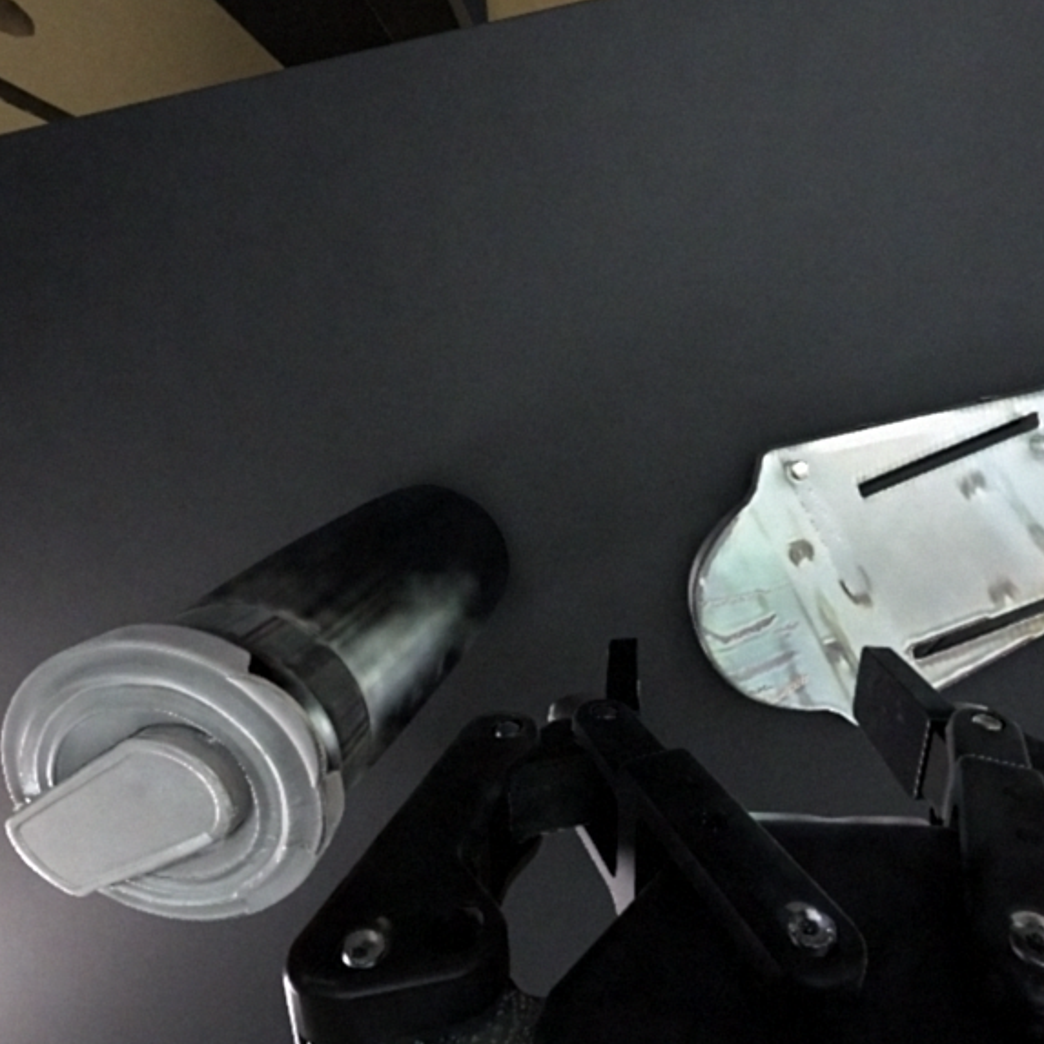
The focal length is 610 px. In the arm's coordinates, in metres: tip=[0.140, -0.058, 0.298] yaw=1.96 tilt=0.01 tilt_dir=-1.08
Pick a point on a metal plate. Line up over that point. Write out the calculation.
Metal plate: pixel (1028, 487)
Going straight down, the gripper lands at: (680, 517)
Error right in the picture ≈ 0.191 m
Error up in the picture ≈ 0.025 m
Picture right, in the arm's axes = (cos(yaw), sin(yaw)) = (cos(1.96), sin(1.96)) = (-0.379, 0.925)
Picture up, in the arm's axes = (-sin(yaw), cos(yaw)) = (-0.925, -0.379)
Move = error right × picture right + error up × picture up = 0.191 × (-0.379, 0.925) + 0.025 × (-0.925, -0.379) = (-0.096, 0.167) m
New position = tip + move = (0.140, -0.058) + (-0.096, 0.167) = (0.044, 0.109) m
Length of the move = √((-0.096)² + 0.167²) = 0.193 m
Lined up before the move (within 0.02 m)? 0.193 ≥ 0.02, so no
